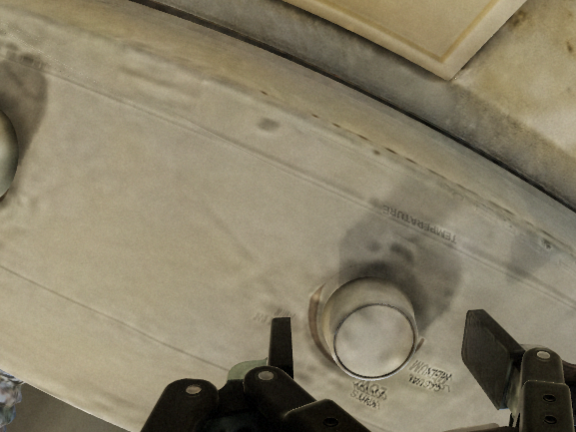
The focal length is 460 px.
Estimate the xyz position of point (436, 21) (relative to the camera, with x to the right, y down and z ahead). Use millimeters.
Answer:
(60, -82, 173)

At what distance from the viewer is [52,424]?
420 millimetres

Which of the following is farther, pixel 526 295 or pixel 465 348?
pixel 526 295

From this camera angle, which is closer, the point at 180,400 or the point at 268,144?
the point at 180,400

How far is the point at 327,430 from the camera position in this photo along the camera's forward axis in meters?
0.08

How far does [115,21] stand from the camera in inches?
7.06

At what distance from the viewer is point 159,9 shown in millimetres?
207

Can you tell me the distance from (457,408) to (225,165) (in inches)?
5.93

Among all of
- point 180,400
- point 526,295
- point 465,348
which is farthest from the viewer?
point 526,295

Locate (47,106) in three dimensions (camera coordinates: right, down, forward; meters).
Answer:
(-0.097, -0.045, 0.166)

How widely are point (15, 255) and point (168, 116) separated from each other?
0.301ft

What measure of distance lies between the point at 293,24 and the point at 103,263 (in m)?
0.13

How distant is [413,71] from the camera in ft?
0.66

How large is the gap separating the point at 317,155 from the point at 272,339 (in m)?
0.07

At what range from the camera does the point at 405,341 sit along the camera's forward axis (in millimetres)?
164

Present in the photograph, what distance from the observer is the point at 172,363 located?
18.6 cm

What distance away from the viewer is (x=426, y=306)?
0.18 m
